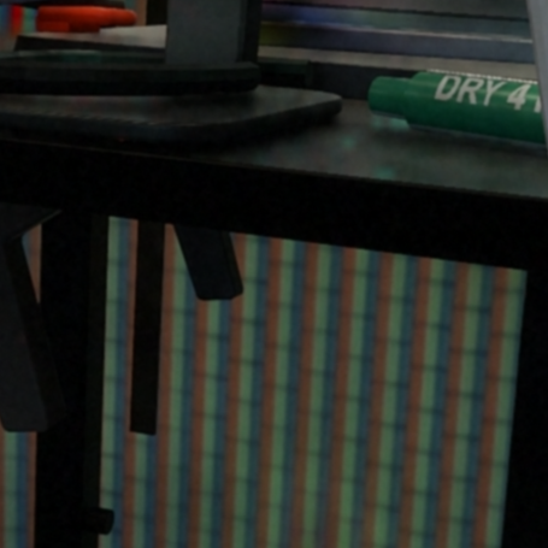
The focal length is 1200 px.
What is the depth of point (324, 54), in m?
0.460
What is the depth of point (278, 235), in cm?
28.4
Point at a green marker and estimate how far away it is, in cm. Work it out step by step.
Location: (477, 106)
Opposite edges: (455, 137), (465, 73)
Size in pixels = sqrt((465 - 455)**2 + (137 - 73)**2) = 65 px
Real size ~ 1.8 cm
Depth = focal length * real size / size in pixels = 1200 * 1.8 / 65 = 33.2 cm
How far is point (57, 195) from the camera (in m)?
0.297
